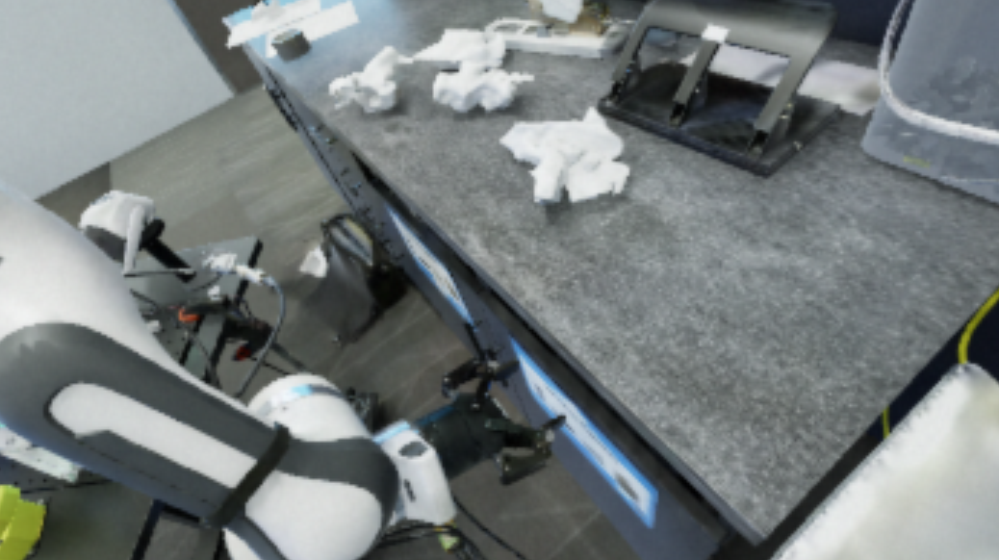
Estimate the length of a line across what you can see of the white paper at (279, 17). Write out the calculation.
Physical size: about 32.1 cm
Edge pixels: (228, 38), (320, 1)
Size in the image = sqrt((320 - 228)^2 + (38 - 1)^2) = 99 px
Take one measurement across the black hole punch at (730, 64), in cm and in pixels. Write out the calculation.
Physical size: about 27.1 cm
Edge pixels: (635, 27), (839, 107)
Size in the image = sqrt((839 - 635)^2 + (107 - 27)^2) = 219 px
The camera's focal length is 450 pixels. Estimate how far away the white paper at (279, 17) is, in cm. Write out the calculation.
Distance from the camera = focal length * physical size / size in the image = 450 * 32.1 / 99 = 145.9 cm
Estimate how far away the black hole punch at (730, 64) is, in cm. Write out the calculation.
Distance from the camera = focal length * physical size / size in the image = 450 * 27.1 / 219 = 55.7 cm
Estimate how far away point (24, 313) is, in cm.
23.2
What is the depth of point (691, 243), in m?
0.48
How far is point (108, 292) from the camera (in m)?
0.27
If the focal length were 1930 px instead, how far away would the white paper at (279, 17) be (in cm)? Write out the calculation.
Distance from the camera = focal length * physical size / size in the image = 1930 * 32.1 / 99 = 625.8 cm
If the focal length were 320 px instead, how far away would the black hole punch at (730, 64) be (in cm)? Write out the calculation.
Distance from the camera = focal length * physical size / size in the image = 320 * 27.1 / 219 = 39.6 cm
